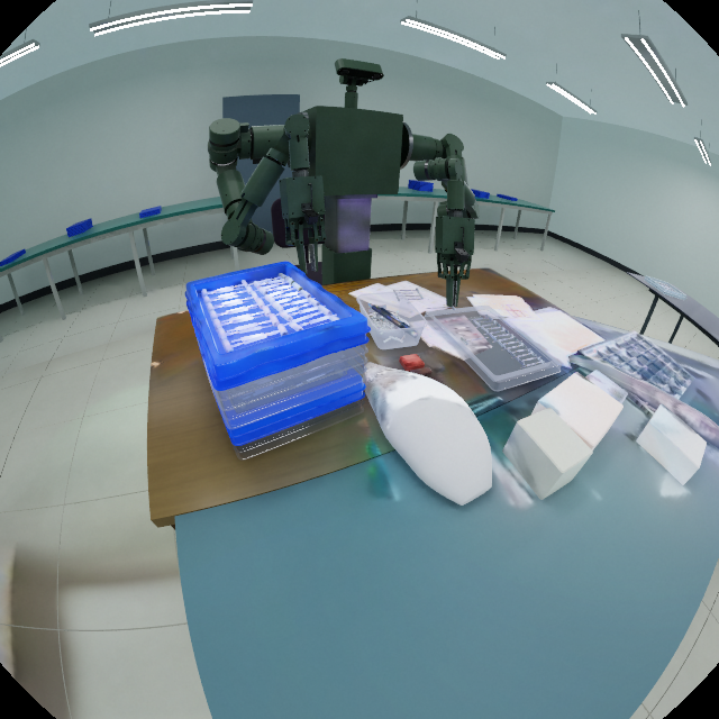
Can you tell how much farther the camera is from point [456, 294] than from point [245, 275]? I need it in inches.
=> 7.7in more distance.
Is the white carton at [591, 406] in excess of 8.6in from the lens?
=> Yes
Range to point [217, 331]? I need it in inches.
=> It's 17.3in away.
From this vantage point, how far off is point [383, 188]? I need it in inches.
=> 37.9in or so.
